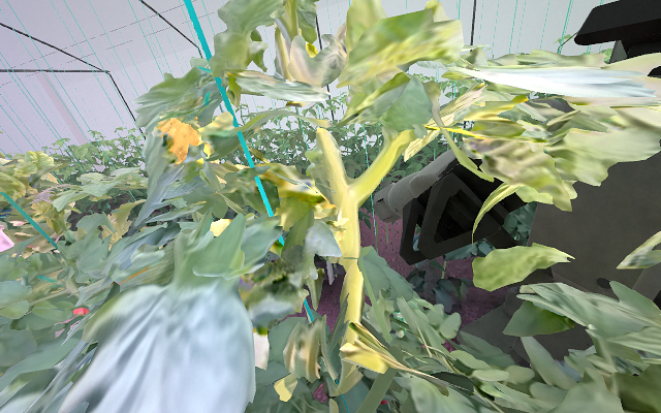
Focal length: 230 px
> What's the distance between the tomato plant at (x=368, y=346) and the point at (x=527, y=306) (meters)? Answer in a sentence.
The point at (x=527, y=306) lies at a distance from the tomato plant at (x=368, y=346) of about 0.367 m.
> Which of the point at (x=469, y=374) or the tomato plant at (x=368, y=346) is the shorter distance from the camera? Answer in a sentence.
Comparing how far the point at (x=469, y=374) and the tomato plant at (x=368, y=346) are from the camera, the nearer is the tomato plant at (x=368, y=346).
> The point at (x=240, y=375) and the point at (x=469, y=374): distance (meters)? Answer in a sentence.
The straight-line distance between the point at (x=240, y=375) and the point at (x=469, y=374) is 0.233 m.
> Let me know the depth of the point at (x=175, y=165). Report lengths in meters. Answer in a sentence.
Along the camera's viewing axis, the point at (x=175, y=165) is 0.138 m out.
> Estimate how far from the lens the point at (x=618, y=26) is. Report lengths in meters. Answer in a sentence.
Measured from the camera, the point at (x=618, y=26) is 0.338 m away.
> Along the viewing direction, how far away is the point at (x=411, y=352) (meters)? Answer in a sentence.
The camera is separated from the point at (x=411, y=352) by 0.236 m.
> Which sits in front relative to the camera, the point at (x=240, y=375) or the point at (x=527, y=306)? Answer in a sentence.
Of the point at (x=527, y=306) and the point at (x=240, y=375), the one nearer the lens is the point at (x=240, y=375).
